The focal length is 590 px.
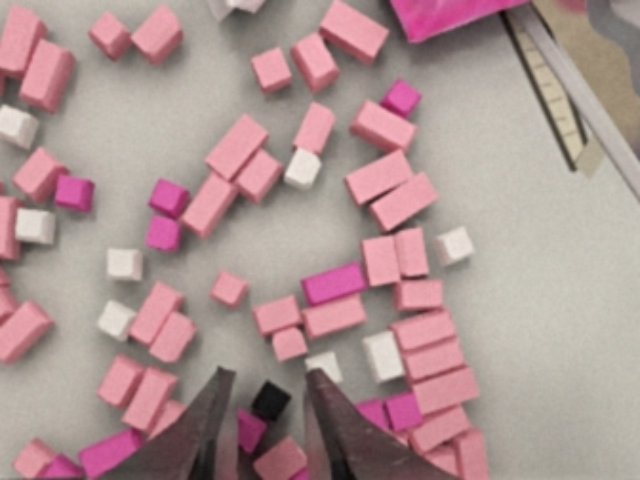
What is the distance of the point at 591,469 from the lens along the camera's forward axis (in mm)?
165

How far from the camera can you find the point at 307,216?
0.166m

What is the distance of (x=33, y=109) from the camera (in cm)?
16.3

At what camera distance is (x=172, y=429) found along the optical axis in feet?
0.327

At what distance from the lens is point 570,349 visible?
0.553 ft

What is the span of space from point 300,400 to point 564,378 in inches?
2.95

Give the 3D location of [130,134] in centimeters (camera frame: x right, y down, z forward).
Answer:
(-5.3, -2.8, 16.5)

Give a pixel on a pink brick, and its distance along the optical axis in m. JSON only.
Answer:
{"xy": [212, 210], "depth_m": 0.157}

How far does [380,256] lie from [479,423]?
2.20 inches

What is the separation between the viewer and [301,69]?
16.7 cm

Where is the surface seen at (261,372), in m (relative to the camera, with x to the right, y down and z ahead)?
(-0.016, 0.038, 0.161)

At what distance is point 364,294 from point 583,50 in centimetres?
34.3

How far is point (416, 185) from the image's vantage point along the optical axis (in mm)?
162

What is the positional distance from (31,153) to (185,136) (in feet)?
0.141

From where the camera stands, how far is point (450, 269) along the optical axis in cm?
16.8
